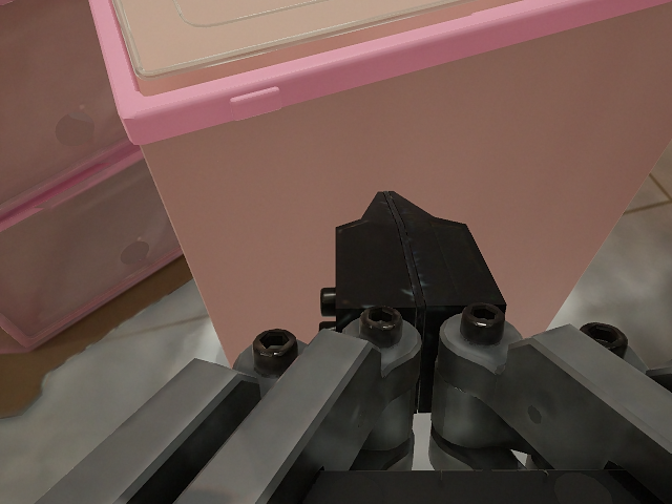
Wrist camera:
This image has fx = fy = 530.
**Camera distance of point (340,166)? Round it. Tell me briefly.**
15 cm from the camera.

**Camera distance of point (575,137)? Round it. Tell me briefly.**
19 cm from the camera.

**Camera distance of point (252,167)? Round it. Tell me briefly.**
14 cm from the camera.

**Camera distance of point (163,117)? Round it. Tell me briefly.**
12 cm from the camera.

